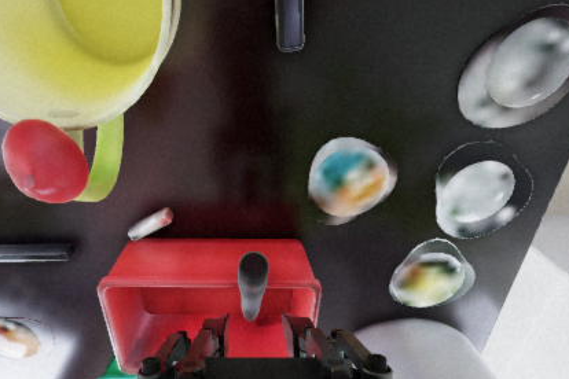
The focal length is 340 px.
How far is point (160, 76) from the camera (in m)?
0.210
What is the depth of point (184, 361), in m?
0.123
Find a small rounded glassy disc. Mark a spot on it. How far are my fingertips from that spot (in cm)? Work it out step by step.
Where the fingertips would meet: pixel (255, 318), depth ≈ 23.1 cm
Small rounded glassy disc: pixel (436, 260), depth ≈ 27.1 cm
Ahead = object depth - fingertip depth = 27.1 - 23.1 = 4.0 cm
Right of the fingertips ≈ 14.6 cm
Down from the fingertips ≈ -3.3 cm
Straight-line distance = sqrt(ahead^2 + right^2 + down^2) = sqrt(4.0^2 + 14.6^2 + (-3.3)^2) = 15.5 cm
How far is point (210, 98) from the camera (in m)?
0.216
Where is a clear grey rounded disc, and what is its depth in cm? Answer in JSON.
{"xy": [469, 184], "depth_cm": 24.0}
